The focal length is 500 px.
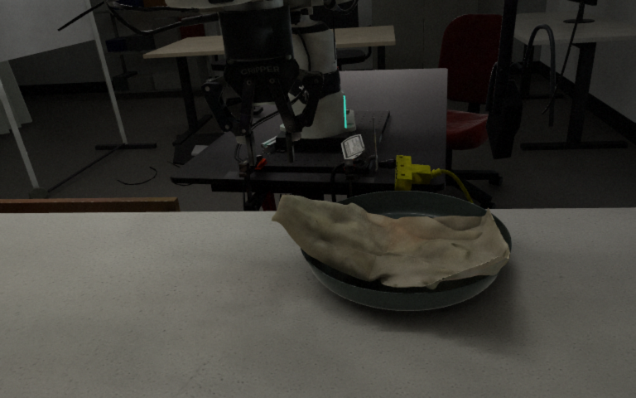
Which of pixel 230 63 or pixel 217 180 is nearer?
pixel 230 63

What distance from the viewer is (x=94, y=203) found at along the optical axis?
3.099ft

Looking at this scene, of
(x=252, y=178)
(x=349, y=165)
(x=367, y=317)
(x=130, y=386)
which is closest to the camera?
(x=130, y=386)

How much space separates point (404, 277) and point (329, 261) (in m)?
0.085

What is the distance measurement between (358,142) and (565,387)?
729 millimetres

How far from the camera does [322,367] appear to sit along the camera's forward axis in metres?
0.464

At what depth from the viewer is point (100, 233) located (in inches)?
29.27

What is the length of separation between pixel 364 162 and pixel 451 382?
0.646 metres

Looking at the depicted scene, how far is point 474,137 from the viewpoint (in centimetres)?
236.8

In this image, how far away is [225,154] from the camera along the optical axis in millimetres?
1246

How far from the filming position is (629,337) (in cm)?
47.2

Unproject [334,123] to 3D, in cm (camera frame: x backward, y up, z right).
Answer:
(-114.9, 17.5, 3.9)

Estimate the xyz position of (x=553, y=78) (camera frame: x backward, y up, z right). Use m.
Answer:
(-1.149, 0.278, 0.543)

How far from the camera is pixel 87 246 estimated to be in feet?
2.326

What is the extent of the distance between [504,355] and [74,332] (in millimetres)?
441

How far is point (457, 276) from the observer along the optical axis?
477 millimetres

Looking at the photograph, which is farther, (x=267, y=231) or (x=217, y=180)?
(x=217, y=180)
